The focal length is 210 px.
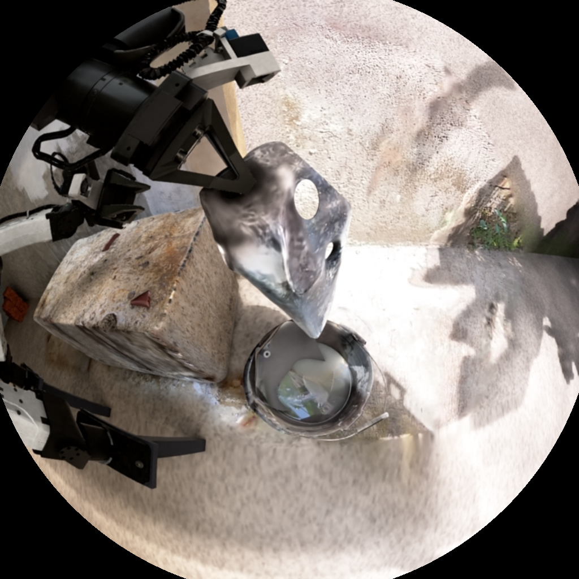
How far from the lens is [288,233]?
0.20m

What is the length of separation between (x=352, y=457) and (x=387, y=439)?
0.12 meters

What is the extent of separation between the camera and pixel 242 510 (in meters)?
0.37

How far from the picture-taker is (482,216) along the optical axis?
0.77m

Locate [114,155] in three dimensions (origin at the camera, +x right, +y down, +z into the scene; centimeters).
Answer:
(-9.7, -7.4, 7.2)

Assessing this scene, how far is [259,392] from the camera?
459 mm

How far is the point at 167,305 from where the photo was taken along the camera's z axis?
0.37 metres

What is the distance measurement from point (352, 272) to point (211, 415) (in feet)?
2.56

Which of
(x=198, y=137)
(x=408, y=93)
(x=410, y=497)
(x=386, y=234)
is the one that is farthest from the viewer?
(x=386, y=234)

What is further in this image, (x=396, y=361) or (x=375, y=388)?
(x=396, y=361)

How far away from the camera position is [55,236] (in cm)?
21.3

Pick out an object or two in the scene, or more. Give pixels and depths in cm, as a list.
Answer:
- large speckled block (106, 318): 35.2 cm
- bucket (331, 381): 52.2 cm

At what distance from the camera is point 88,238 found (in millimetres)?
580

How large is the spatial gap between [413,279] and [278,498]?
99.7cm

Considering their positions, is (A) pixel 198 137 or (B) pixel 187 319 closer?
(A) pixel 198 137

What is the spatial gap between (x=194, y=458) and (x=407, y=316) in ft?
3.03

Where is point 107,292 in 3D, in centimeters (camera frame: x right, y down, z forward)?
(-45.9, 0.6, 39.6)

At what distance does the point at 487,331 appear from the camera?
655 mm
